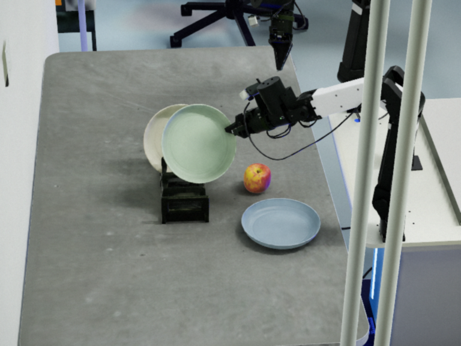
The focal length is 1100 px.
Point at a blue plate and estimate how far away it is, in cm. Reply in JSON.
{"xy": [266, 231], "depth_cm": 271.7}
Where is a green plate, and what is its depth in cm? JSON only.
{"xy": [206, 152], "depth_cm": 277.0}
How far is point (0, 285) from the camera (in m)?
2.166
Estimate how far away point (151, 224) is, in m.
2.745
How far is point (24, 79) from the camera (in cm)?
282.2
